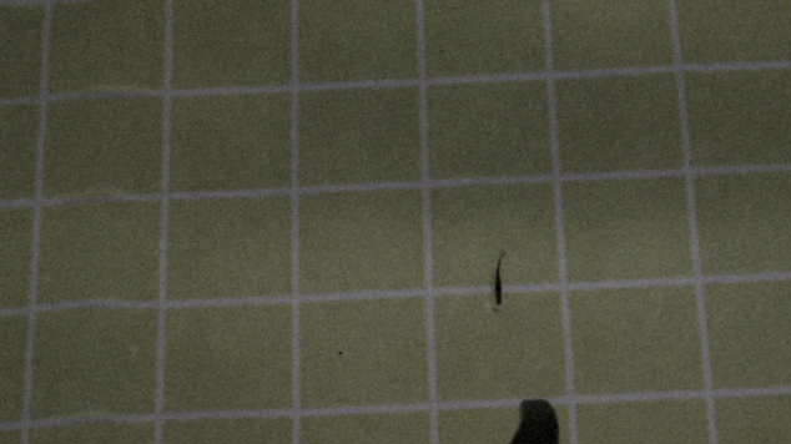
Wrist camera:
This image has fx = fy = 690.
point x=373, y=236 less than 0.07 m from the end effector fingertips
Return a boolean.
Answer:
False
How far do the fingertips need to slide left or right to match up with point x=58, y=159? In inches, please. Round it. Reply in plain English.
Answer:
The lateral move that lines the hand up with point x=58, y=159 is 8 in left.
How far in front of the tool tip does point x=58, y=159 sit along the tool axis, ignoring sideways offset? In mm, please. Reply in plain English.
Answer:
The forward distance from the fingertips along the gripper's axis to point x=58, y=159 is 151 mm.
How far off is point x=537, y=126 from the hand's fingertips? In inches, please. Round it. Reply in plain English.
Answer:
Point x=537, y=126 is located 6 in from the end effector's fingertips.
